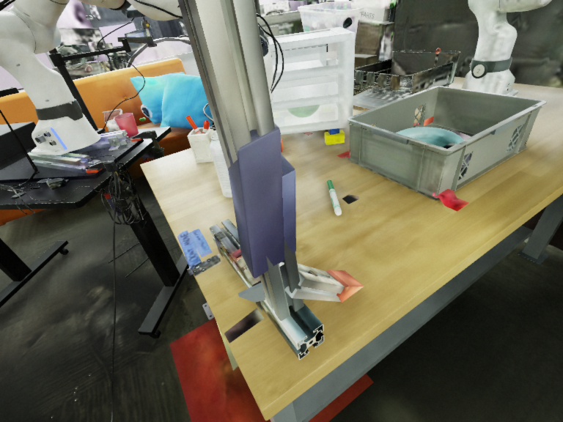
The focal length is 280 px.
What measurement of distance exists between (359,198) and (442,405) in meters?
0.823

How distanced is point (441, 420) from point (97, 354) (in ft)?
4.524

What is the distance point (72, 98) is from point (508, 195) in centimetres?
126.5

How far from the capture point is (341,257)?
510 millimetres

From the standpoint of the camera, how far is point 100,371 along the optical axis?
116.9 centimetres

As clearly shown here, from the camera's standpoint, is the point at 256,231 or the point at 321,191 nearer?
the point at 256,231

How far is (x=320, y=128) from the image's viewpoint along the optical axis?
885 mm

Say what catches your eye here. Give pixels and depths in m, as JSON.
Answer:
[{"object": "gray plastic bin", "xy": [499, 113], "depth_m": 0.769}]

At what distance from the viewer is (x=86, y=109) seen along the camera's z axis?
1.220 metres

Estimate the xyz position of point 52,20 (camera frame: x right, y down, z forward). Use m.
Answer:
(-0.626, -0.520, 0.758)

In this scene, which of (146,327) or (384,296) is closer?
(384,296)

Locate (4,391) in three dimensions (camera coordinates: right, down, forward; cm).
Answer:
(-114.8, 75.0, 115.0)

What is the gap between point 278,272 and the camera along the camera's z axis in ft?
1.056

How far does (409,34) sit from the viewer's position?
1560mm

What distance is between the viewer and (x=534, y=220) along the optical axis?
140.2 cm

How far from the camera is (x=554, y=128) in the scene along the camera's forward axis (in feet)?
2.692

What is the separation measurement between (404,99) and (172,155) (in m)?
0.792

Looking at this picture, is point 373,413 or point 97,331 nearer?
point 373,413
